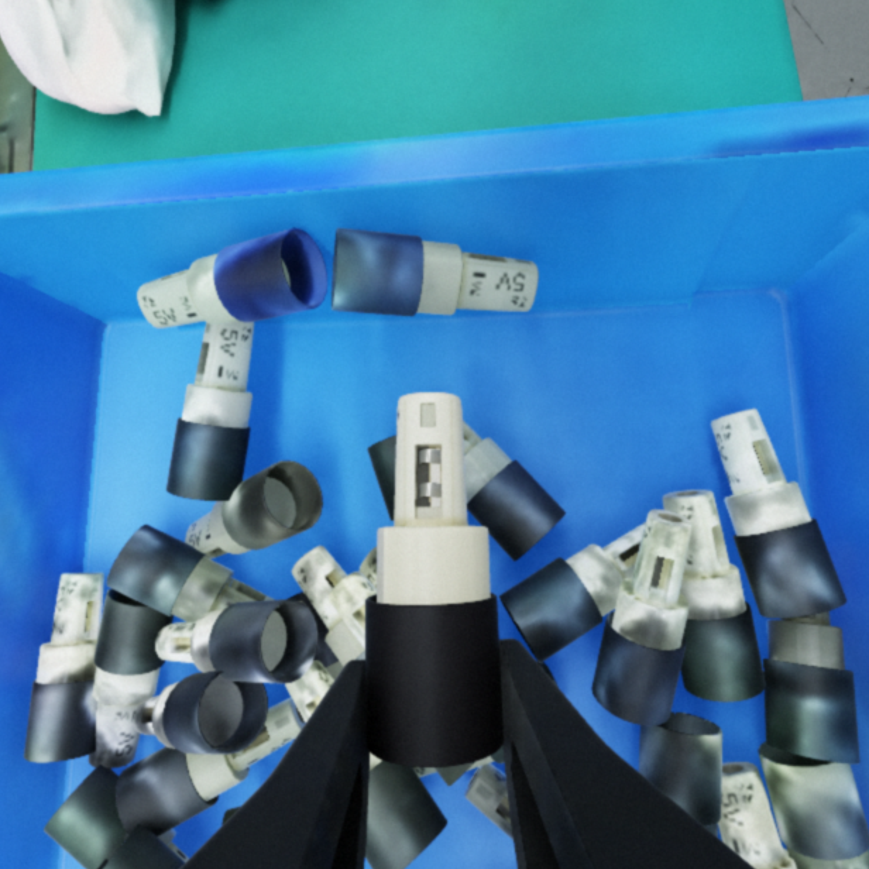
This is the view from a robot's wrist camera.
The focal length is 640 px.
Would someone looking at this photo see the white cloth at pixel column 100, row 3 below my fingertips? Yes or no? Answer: no
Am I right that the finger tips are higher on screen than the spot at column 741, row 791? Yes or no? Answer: yes
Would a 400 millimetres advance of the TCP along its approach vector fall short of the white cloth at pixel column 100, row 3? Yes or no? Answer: no
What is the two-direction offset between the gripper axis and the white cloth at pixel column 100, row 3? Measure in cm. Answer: left by 12.4 centimetres, up by 13.7 centimetres
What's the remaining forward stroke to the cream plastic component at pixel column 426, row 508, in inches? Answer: 0.4 inches
